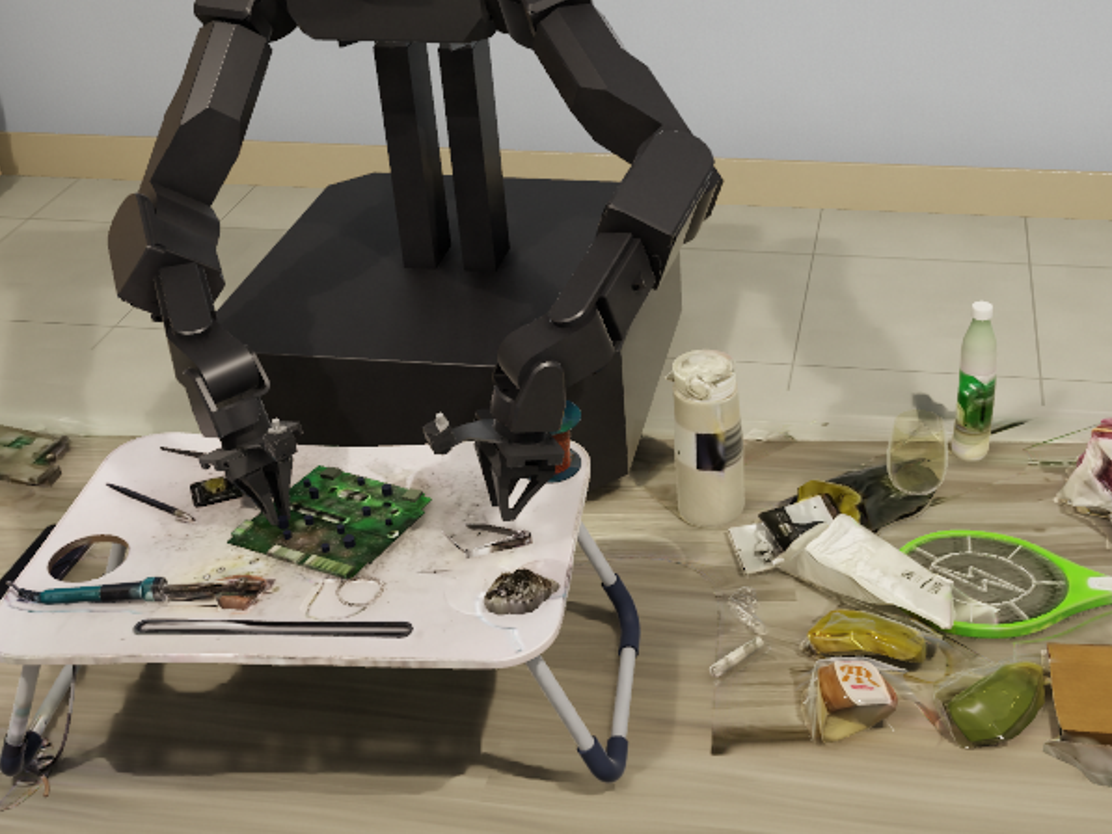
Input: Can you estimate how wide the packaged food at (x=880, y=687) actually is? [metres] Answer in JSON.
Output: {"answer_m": 0.13}
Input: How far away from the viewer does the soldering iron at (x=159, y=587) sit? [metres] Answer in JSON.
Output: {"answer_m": 1.53}
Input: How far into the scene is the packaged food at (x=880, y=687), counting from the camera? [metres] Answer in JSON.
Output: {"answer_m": 1.67}
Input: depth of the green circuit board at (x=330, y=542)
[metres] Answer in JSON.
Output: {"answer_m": 1.62}
